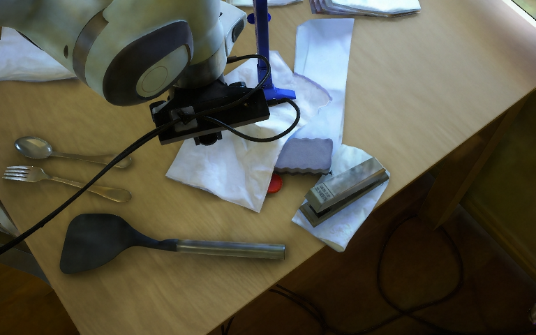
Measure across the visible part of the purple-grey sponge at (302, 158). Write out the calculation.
Actual size ~ 6.0 cm
Opposite edges: (302, 138), (302, 175)
Size in pixels = 175 - 138 = 37 px
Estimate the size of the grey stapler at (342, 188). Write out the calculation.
Actual size ~ 13.9 cm
Opposite edges: (303, 214), (381, 163)
Size in pixels = sqrt((381 - 303)**2 + (214 - 163)**2) = 93 px
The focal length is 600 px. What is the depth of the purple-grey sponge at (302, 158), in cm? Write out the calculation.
Depth = focal length * actual size / size in pixels = 600 * 6.0 / 37 = 97.3 cm
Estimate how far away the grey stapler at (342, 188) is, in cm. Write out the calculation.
Depth = focal length * actual size / size in pixels = 600 * 13.9 / 93 = 89.7 cm
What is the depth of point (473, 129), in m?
0.98
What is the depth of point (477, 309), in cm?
158.7
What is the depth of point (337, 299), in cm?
160.9
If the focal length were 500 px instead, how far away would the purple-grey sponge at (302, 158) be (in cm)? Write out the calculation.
Depth = focal length * actual size / size in pixels = 500 * 6.0 / 37 = 81.1 cm
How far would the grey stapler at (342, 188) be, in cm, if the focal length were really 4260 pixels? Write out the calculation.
Depth = focal length * actual size / size in pixels = 4260 * 13.9 / 93 = 636.7 cm
